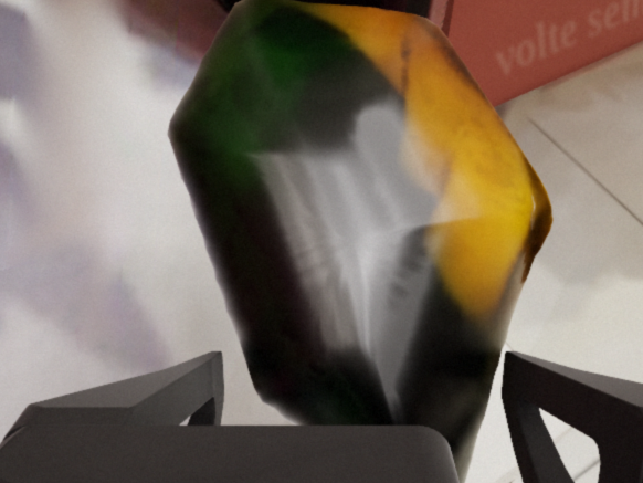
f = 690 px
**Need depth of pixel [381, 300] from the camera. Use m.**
0.154 m

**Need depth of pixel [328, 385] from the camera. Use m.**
0.153 m

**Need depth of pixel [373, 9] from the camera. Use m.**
0.194 m

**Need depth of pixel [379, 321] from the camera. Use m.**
0.153 m

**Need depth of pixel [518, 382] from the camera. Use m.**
0.174 m

